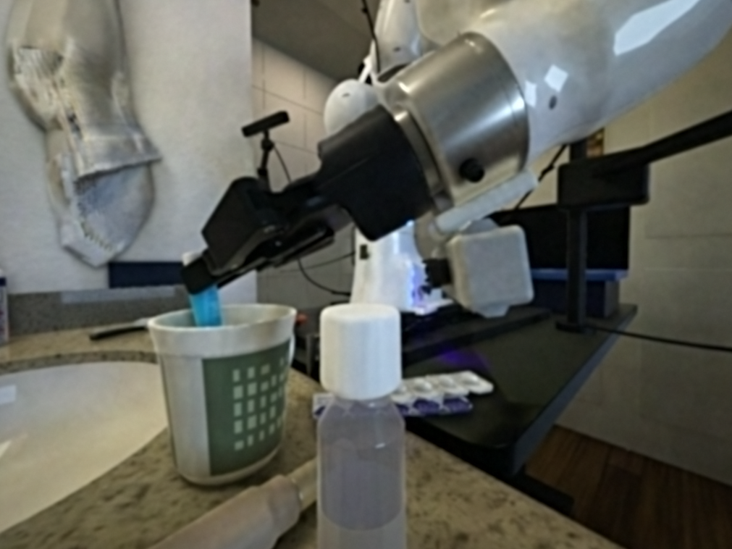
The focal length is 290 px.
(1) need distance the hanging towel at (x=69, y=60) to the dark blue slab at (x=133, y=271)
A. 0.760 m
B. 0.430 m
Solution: B
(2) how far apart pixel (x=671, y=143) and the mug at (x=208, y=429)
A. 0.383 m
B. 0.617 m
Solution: B
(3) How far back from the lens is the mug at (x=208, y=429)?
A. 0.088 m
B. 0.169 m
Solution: B
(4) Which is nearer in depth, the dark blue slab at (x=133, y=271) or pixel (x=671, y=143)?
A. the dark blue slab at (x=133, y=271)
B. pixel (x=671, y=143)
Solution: B
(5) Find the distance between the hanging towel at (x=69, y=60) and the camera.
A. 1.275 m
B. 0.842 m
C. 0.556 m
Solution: C
